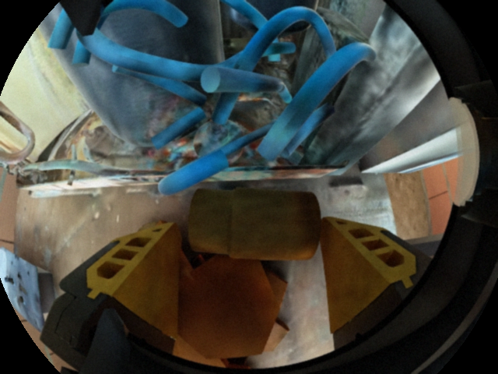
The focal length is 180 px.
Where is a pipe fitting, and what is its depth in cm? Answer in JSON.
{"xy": [271, 230], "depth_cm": 8.5}
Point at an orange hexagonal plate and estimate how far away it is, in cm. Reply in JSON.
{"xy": [214, 323], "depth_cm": 7.8}
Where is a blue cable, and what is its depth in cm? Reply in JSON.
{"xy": [341, 61], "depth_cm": 3.3}
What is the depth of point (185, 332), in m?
0.074
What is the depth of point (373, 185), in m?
0.140
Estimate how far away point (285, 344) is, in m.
0.097
